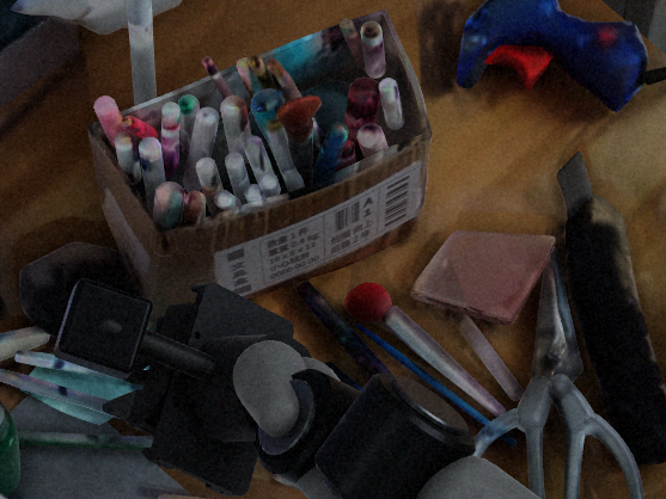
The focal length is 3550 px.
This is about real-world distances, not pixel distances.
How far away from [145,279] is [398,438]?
0.312m

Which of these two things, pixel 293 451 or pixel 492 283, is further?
pixel 492 283

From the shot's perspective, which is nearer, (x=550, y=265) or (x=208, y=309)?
(x=208, y=309)

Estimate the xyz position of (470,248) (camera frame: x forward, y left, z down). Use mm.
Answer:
(2058, -80, 0)

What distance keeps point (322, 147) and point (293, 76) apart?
7.9cm

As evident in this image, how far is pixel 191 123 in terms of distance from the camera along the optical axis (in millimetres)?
1971

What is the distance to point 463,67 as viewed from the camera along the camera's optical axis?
83.31 inches

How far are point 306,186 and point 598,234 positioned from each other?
19.8 centimetres

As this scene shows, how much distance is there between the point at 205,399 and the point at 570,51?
0.365 meters

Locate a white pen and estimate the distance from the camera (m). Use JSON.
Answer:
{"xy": [74, 396], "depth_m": 2.010}

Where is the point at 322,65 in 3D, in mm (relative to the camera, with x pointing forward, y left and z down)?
(2027, 6, -105)

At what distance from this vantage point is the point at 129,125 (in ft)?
6.330

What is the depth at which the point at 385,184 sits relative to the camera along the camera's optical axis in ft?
6.546

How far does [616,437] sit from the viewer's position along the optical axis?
198.5 centimetres

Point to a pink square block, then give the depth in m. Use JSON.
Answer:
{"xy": [487, 289], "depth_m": 2.045}

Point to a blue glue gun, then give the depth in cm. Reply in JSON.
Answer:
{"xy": [538, 24], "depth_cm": 211.9}

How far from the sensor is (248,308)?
6.330ft

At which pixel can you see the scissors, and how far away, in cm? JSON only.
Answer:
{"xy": [557, 321], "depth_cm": 204.2}

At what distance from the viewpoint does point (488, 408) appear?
2.017 meters

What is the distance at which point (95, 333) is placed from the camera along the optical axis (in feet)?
6.083

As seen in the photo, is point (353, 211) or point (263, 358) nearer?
point (263, 358)

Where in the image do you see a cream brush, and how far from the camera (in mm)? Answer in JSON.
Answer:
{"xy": [13, 339], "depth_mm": 2023}
